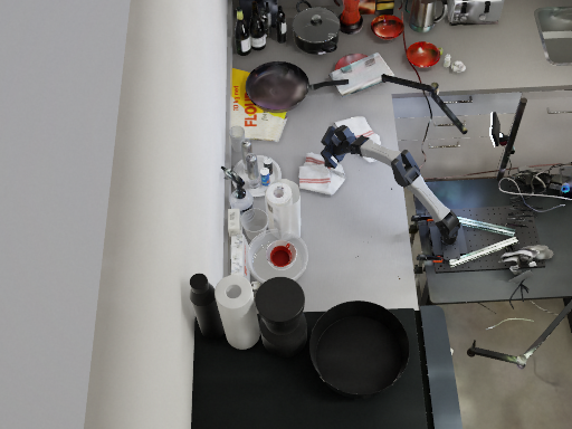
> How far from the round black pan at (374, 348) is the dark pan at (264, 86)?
196 cm
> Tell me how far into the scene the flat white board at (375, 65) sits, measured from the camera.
389 cm
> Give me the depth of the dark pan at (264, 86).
391 cm
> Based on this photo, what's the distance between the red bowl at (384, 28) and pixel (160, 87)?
243 cm
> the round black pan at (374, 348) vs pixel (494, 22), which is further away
pixel (494, 22)
